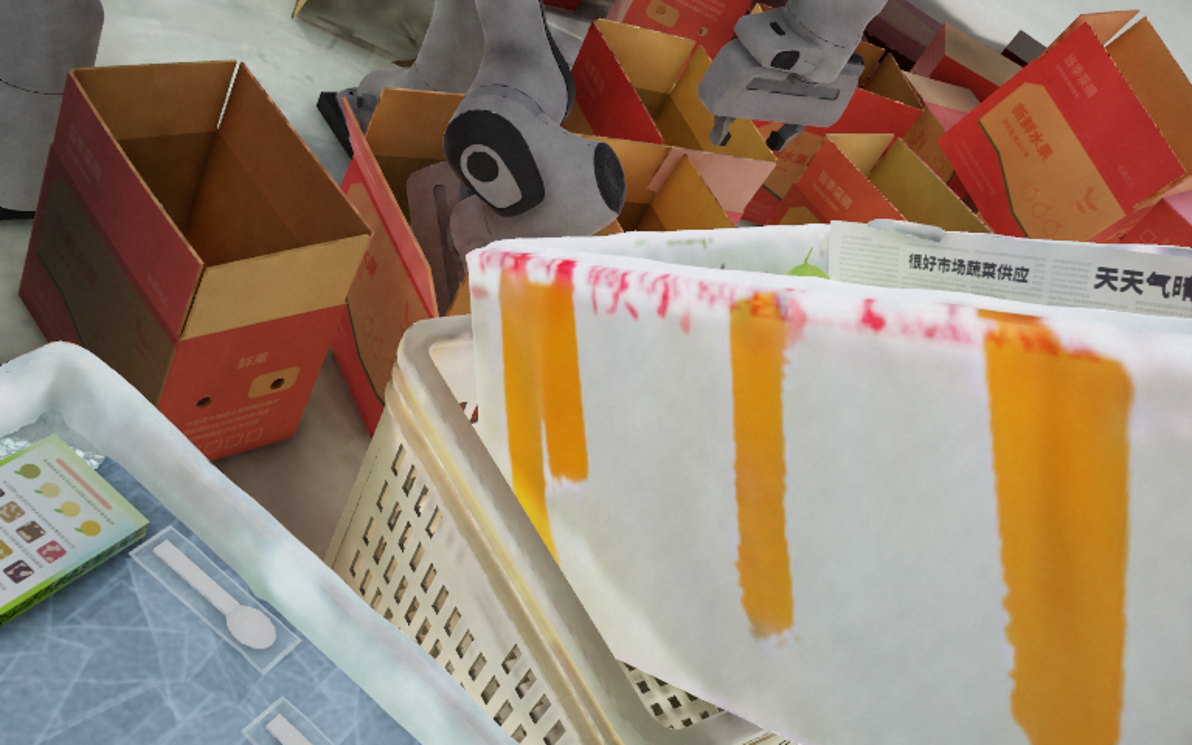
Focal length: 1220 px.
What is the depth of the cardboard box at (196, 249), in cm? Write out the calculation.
True span ≈ 30.2 cm
Edge pixels: (40, 187), (344, 308)
Span in pixels = √((344 - 40)² + (308 - 187)²) = 327 px
Distance = focal length · true span / span in pixels = 1220 · 30.2 / 327 = 112.7 cm
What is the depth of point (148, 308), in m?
1.031
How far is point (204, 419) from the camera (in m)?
1.121
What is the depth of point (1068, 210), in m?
1.706
